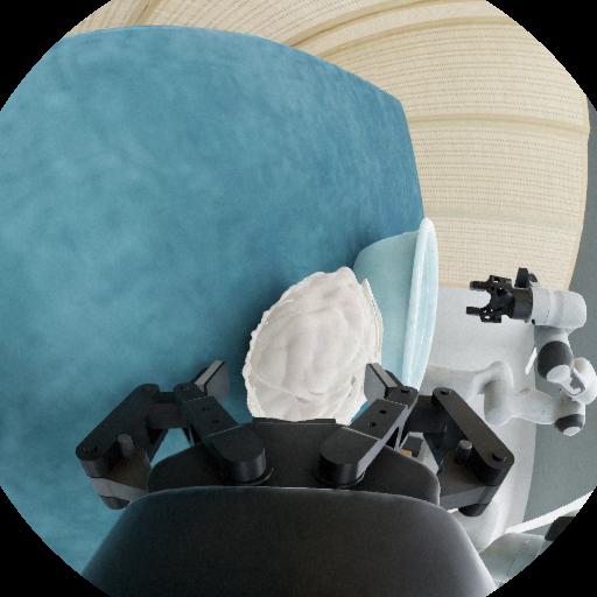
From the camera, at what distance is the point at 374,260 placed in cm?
27.0

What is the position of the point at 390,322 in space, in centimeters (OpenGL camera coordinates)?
(9.3, -2.4, -23.4)

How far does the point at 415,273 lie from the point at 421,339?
0.239 meters

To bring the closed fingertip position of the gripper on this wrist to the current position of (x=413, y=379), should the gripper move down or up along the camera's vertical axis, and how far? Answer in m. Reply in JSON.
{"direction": "down", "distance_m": 0.079}

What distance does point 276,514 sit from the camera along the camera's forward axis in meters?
0.019

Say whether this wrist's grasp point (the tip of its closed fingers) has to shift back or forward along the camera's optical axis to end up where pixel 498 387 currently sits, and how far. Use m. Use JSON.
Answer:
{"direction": "forward", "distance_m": 0.397}

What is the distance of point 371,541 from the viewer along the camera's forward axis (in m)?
0.016

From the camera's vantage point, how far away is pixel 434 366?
723mm

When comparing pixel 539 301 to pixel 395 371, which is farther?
pixel 539 301

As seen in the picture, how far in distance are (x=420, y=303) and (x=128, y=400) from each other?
1.459 ft

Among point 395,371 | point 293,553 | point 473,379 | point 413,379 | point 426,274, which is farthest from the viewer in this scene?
point 473,379

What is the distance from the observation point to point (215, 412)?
73 mm

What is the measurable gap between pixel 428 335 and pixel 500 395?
0.461 meters

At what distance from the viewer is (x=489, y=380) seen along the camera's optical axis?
0.601 meters

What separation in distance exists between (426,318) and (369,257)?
0.695 feet

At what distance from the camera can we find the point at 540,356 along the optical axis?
345 mm

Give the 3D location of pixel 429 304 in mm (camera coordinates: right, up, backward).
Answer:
(241, -12, -402)

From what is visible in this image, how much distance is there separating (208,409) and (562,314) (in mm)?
655

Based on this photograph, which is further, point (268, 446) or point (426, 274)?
point (426, 274)

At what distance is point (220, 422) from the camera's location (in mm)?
68

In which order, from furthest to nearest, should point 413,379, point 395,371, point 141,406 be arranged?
point 413,379 > point 395,371 > point 141,406

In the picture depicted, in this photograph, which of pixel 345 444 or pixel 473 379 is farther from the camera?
pixel 473 379

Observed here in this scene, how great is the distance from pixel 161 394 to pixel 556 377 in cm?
68.2

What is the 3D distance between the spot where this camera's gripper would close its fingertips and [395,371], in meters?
0.147

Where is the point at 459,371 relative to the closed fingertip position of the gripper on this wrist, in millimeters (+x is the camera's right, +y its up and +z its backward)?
(544, -197, -517)

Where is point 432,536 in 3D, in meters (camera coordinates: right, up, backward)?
(0.016, -0.029, -0.016)

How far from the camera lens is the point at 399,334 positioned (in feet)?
0.741
